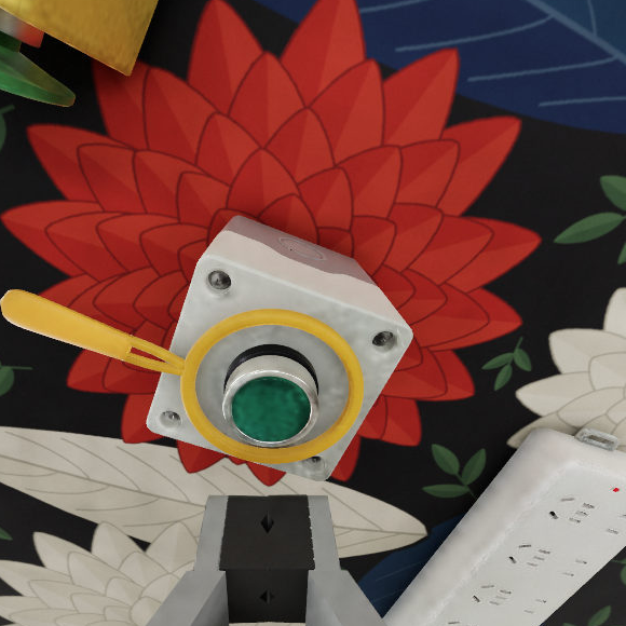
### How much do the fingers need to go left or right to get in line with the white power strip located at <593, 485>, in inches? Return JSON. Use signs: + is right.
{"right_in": 6.9}

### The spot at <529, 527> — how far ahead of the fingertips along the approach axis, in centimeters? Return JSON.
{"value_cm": 7.4}

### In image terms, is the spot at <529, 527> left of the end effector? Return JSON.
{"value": false}

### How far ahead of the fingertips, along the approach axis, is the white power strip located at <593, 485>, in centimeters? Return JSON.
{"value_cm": 7.3}

